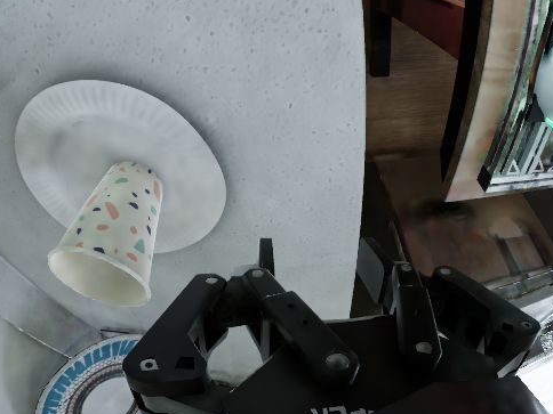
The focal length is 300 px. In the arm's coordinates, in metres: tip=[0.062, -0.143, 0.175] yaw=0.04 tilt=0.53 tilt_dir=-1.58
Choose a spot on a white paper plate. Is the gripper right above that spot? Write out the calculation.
White paper plate: at (51, 124)
Where the gripper would land: (298, 140)
Gap right in the picture ≈ -0.218 m
Gap up in the picture ≈ 0.025 m
Picture right, in the arm's axes = (cos(yaw), sin(yaw)) = (cos(0.04), sin(0.04)) = (0.999, 0.040)
Picture up, in the arm's axes = (-sin(yaw), cos(yaw)) = (-0.040, 0.999)
Move = gap right * picture right + gap up * picture up = -0.218 * (0.999, 0.040) + 0.025 * (-0.040, 0.999) = (-0.219, 0.016) m
Goal = tip + move = (0.062, -0.143) + (-0.219, 0.016) = (-0.157, -0.127) m
Length of the move = sqrt((-0.219)^2 + 0.016^2) = 0.220 m
Lined up (within 0.02 m)? 0.220 >= 0.02, so no
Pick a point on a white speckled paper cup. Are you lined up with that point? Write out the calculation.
White speckled paper cup: at (102, 250)
Where the gripper would land: (298, 140)
Gap right in the picture ≈ -0.137 m
Gap up in the picture ≈ -0.018 m
Picture right, in the arm's axes = (cos(yaw), sin(yaw)) = (cos(0.04), sin(0.04)) = (0.999, 0.040)
Picture up, in the arm's axes = (-sin(yaw), cos(yaw)) = (-0.040, 0.999)
Move = gap right * picture right + gap up * picture up = -0.137 * (0.999, 0.040) + (-0.018) * (-0.040, 0.999) = (-0.136, -0.023) m
Goal = tip + move = (0.062, -0.143) + (-0.136, -0.023) = (-0.074, -0.166) m
Length of the move = sqrt((-0.136)^2 + (-0.023)^2) = 0.138 m
Lined up (within 0.02 m)? 0.138 >= 0.02, so no
